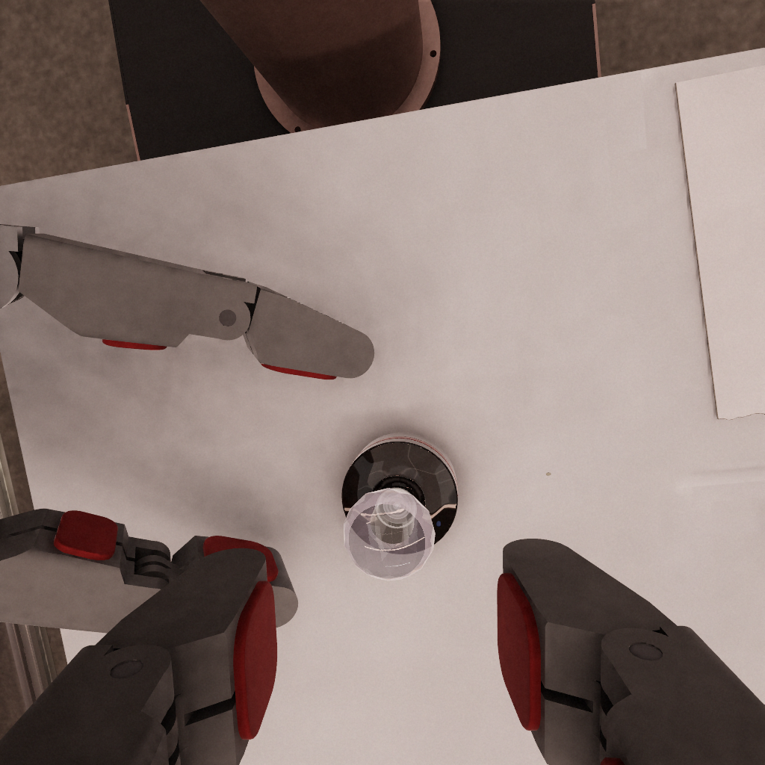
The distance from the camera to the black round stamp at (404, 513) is 21.0 centimetres.
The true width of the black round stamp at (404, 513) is 5.2 centimetres.
